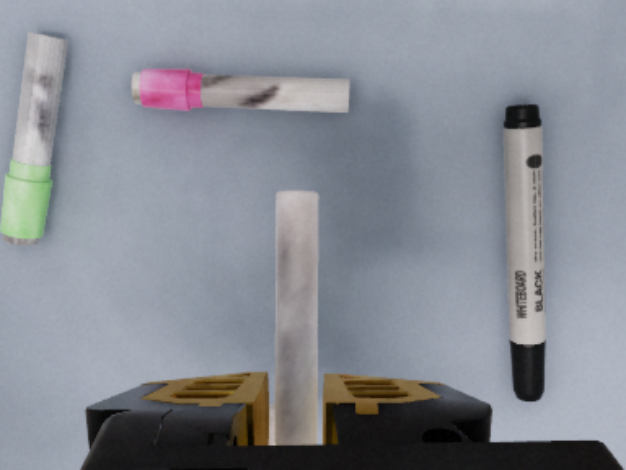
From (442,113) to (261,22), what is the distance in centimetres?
9.2

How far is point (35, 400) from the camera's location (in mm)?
360

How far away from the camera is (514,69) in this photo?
320 millimetres

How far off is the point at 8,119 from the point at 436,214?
0.677 feet

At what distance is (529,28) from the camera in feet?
1.04

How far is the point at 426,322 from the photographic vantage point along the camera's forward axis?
1.134ft

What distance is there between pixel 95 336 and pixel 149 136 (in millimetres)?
105

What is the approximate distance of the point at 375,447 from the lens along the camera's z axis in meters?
0.09

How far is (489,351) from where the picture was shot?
0.35m

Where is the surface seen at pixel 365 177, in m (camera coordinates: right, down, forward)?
(0.025, -0.027, 0.332)

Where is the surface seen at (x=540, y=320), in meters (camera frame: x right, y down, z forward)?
(0.106, 0.040, 0.330)

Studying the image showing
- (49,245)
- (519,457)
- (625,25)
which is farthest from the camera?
(49,245)

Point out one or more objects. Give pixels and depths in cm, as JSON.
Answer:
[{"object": "white marker", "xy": [530, 325], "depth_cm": 32.9}, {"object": "white cylindrical stick", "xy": [290, 310], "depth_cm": 16.9}, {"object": "pink capped marker", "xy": [315, 98], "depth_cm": 31.1}, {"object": "green capped marker", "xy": [28, 146], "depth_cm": 31.7}]

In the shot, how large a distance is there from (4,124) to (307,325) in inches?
9.01

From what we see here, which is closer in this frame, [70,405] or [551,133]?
[551,133]

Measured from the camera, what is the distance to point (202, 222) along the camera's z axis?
33.8 centimetres

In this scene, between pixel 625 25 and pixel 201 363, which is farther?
pixel 201 363

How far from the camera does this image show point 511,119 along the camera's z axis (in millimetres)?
314
